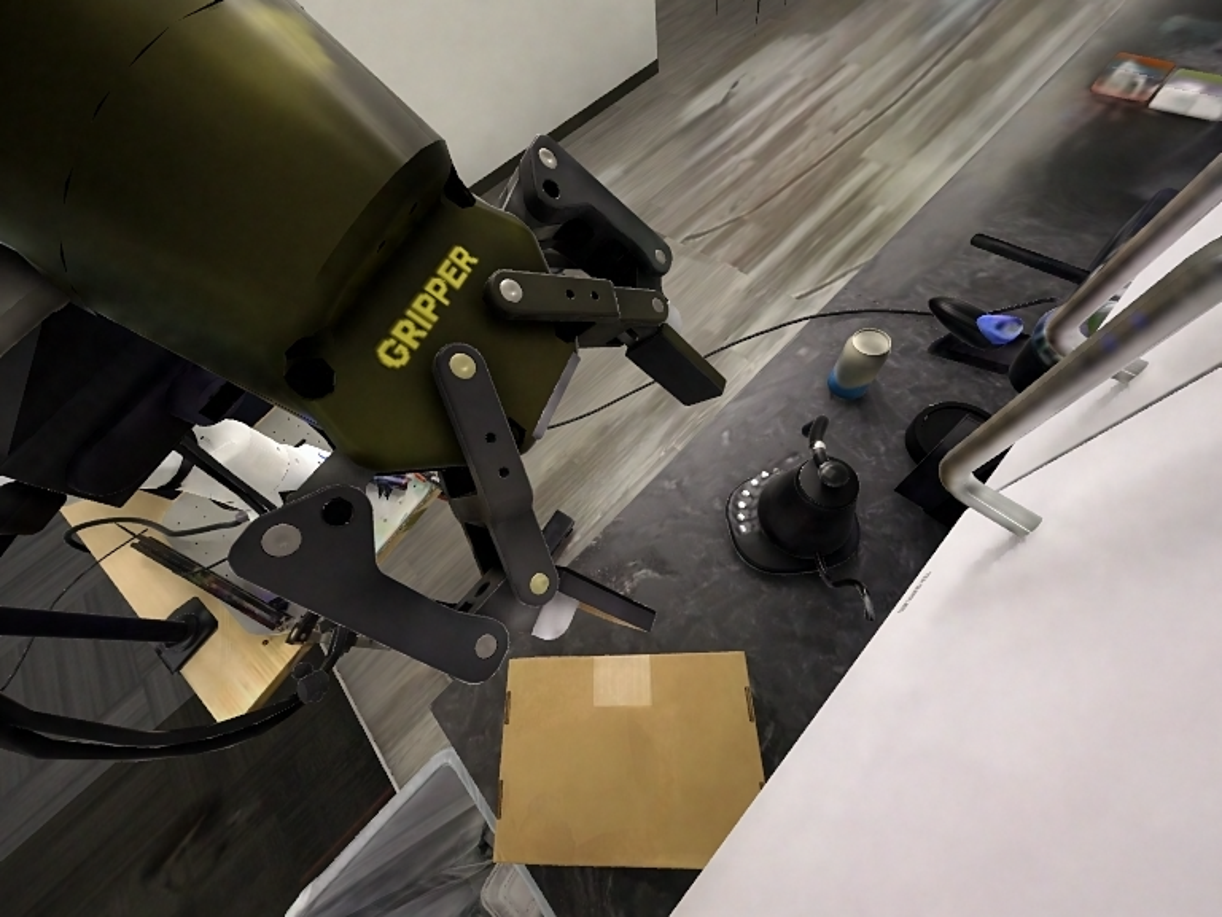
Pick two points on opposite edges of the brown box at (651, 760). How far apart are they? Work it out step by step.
Physical span ≈ 31.7 cm
Edges: (501, 760), (762, 760)
Span in pixels = 762 - 501 = 261 px
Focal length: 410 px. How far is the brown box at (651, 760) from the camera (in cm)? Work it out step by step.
Depth = focal length × physical span / span in pixels = 410 × 31.7 / 261 = 49.8 cm
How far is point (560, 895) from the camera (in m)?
0.516
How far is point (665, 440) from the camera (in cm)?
175.8
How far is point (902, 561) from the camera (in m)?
0.626
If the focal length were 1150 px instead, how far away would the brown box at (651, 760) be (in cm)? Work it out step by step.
Depth = focal length × physical span / span in pixels = 1150 × 31.7 / 261 = 139.7 cm
